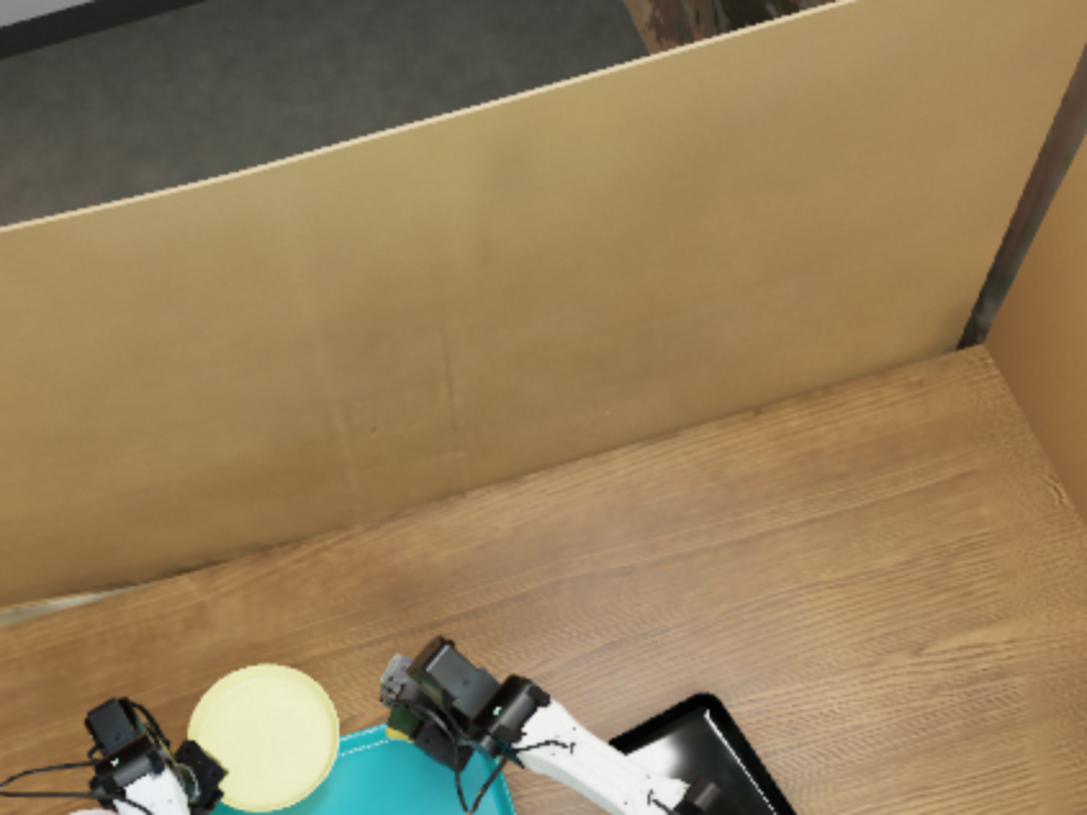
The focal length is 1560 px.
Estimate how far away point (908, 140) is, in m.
1.637
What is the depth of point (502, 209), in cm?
155.9
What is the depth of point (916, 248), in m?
1.831
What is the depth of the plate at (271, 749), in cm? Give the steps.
Real size ≈ 17.9 cm
Opposite edges: (235, 671), (301, 799)
Apparent size = √((301 - 235)² + (799 - 671)²) = 144 px
Distance = focal length × real size / apparent size = 1560 × 17.9 / 144 = 193.9 cm
